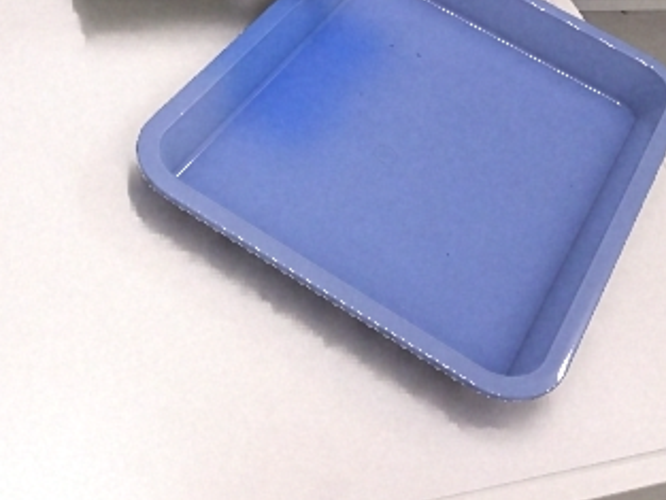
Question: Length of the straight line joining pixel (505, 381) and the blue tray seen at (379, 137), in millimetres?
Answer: About 190 mm apart.

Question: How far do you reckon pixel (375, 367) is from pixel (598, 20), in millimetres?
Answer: Looks like 639 mm.

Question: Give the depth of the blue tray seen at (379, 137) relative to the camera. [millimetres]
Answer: I'd say 625 mm.

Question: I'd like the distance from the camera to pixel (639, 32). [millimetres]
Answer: Its depth is about 1076 mm.

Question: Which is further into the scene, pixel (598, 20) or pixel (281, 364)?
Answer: Probably pixel (598, 20).

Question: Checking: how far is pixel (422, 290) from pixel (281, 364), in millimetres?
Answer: Roughly 97 mm in a straight line.

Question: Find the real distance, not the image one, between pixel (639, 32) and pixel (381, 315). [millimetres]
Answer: Looks like 694 mm.

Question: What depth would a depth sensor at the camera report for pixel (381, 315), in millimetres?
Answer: 503 mm.

